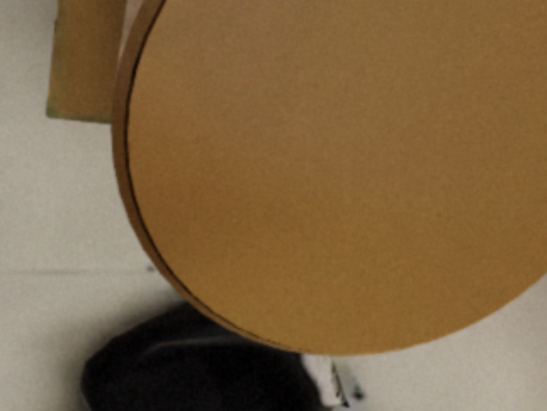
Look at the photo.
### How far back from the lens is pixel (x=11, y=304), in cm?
Approximately 27.0 cm.

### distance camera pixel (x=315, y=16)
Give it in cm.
Approximately 13.3 cm.

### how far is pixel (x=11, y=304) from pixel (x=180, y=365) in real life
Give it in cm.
Approximately 5.2 cm.

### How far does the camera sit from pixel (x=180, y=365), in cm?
Approximately 27.4 cm.

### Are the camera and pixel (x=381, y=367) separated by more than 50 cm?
Nope.

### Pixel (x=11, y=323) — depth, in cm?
Approximately 27.3 cm.

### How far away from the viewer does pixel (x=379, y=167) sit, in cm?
Approximately 14.5 cm.

